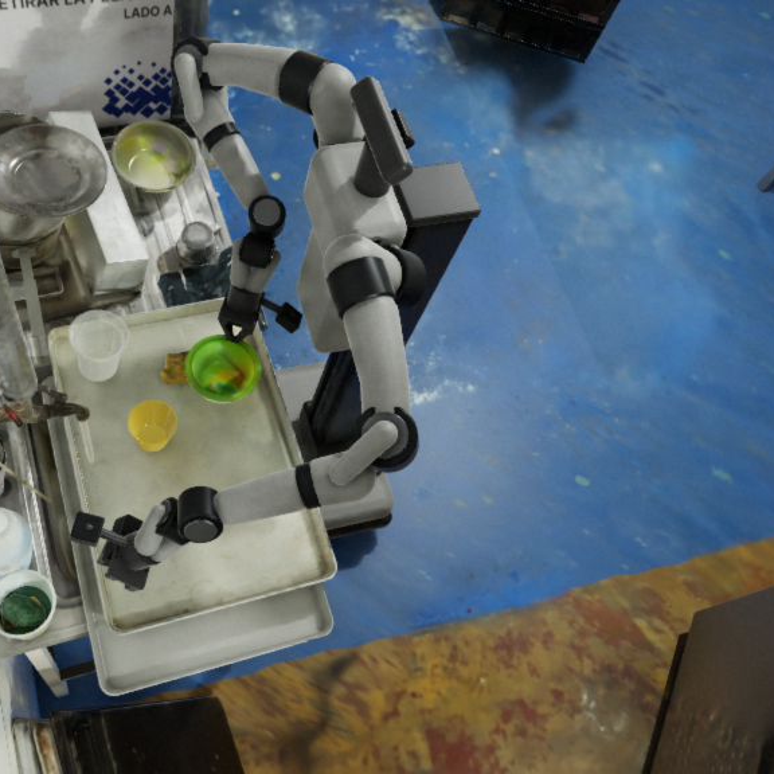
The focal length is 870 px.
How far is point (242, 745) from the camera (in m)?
2.150
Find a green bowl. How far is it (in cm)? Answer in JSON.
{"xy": [221, 374], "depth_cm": 164.4}
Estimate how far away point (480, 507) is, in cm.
252.9
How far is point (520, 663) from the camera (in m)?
2.331
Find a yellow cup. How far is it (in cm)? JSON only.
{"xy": [153, 407], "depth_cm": 160.0}
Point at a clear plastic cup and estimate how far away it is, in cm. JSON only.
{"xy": [85, 336], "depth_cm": 164.6}
